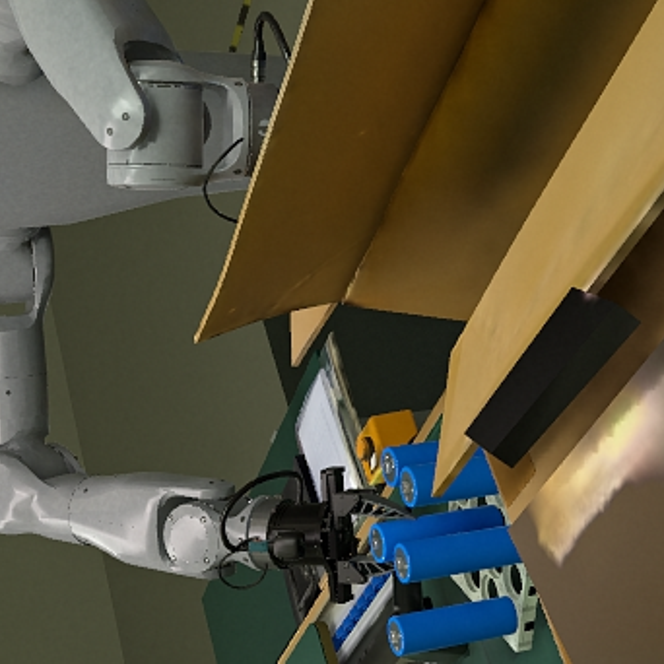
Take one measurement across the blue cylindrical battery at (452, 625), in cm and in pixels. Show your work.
Real size ≈ 13.8 cm
Edges: (388, 637), (516, 614)
Apparent size = √((516 - 388)² + (637 - 614)²) = 130 px
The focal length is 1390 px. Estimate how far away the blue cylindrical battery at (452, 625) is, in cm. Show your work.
Depth = focal length · real size / apparent size = 1390 · 13.8 / 130 = 147.6 cm
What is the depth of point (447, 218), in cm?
111.8
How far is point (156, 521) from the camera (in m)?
1.56
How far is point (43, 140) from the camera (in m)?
1.54
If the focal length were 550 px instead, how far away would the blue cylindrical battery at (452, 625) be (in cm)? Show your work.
Depth = focal length · real size / apparent size = 550 · 13.8 / 130 = 58.4 cm
